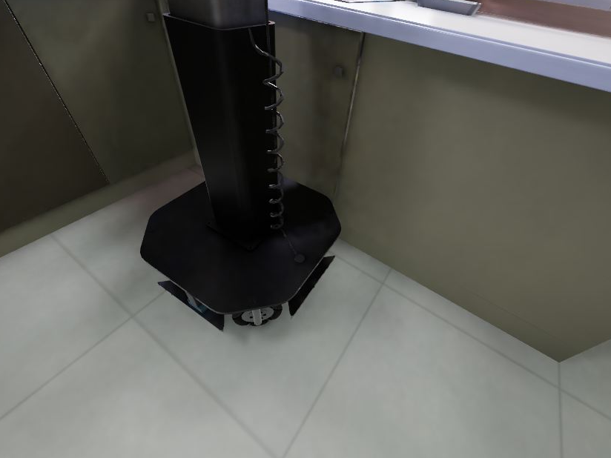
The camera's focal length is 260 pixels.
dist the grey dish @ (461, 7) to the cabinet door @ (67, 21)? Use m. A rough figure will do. 1.18
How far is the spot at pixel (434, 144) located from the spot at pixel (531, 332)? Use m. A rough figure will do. 0.71
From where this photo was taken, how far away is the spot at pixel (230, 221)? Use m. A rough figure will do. 0.75
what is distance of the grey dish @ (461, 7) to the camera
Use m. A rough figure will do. 0.71
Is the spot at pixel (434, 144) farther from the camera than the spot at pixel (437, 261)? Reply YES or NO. NO.
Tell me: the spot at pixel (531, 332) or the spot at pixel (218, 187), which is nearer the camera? spot at pixel (218, 187)
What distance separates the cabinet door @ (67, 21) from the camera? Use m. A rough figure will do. 0.80
